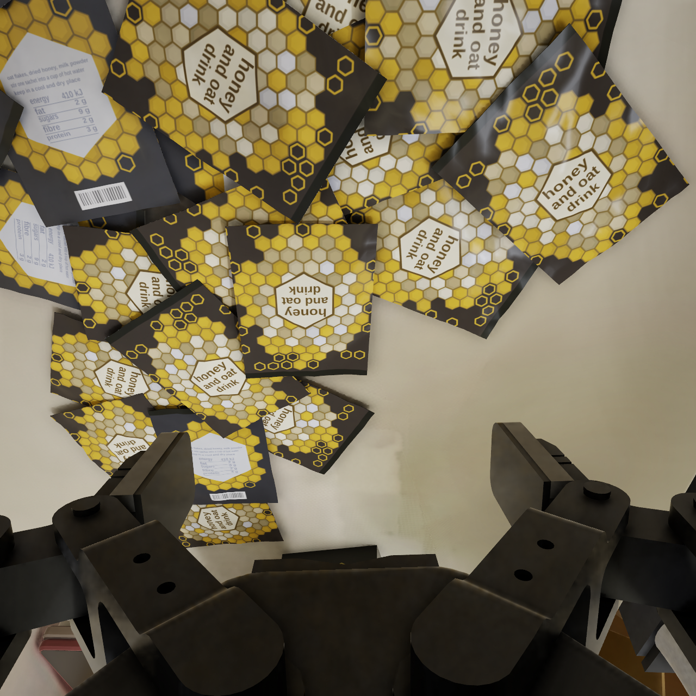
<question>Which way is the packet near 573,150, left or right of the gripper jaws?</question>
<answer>Right, no doubt.</answer>
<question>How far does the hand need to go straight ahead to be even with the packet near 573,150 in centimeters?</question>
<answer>I'd say 10.4 cm.</answer>
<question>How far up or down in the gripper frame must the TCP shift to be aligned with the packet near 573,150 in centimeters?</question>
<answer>9.7 cm up relative to the gripper axis.</answer>
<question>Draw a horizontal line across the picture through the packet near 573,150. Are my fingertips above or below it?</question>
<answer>In the picture, the fingertips are below the packet near 573,150.</answer>
